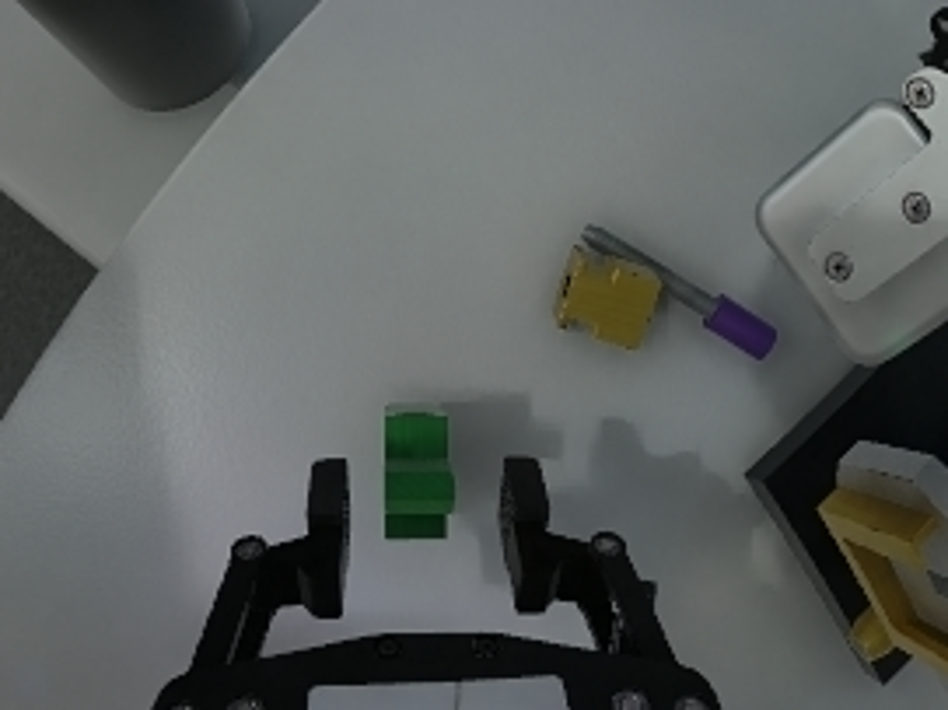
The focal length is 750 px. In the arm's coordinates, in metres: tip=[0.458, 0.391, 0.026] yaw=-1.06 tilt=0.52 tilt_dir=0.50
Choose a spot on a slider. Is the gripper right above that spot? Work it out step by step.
Slider: at (613, 302)
Going straight down, the gripper lands at: (422, 482)
Error right in the picture ≈ 0.062 m
Error up in the picture ≈ 0.050 m
Picture right, in the arm's axes = (cos(yaw), sin(yaw)) = (cos(-1.06), sin(-1.06)) = (0.489, -0.872)
Picture up, in the arm's axes = (-sin(yaw), cos(yaw)) = (0.872, 0.489)
Move = error right * picture right + error up * picture up = 0.062 * (0.489, -0.872) + 0.050 * (0.872, 0.489) = (0.074, -0.030) m
New position = tip + move = (0.458, 0.391) + (0.074, -0.030) = (0.532, 0.361) m
Distance to move = sqrt(0.074^2 + (-0.030)^2) = 0.080 m
Lined up (within 0.02 m)? 0.080 >= 0.02, so no
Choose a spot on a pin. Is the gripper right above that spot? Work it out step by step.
Pin: at (725, 320)
Going straight down, the gripper lands at: (422, 482)
Error right in the picture ≈ 0.105 m
Error up in the picture ≈ 0.047 m
Picture right, in the arm's axes = (cos(yaw), sin(yaw)) = (cos(-1.06), sin(-1.06)) = (0.489, -0.872)
Picture up, in the arm's axes = (-sin(yaw), cos(yaw)) = (0.872, 0.489)
Move = error right * picture right + error up * picture up = 0.105 * (0.489, -0.872) + 0.047 * (0.872, 0.489) = (0.092, -0.069) m
New position = tip + move = (0.458, 0.391) + (0.092, -0.069) = (0.550, 0.322) m
Distance to move = sqrt(0.092^2 + (-0.069)^2) = 0.115 m
Lined up (within 0.02 m)? 0.115 >= 0.02, so no
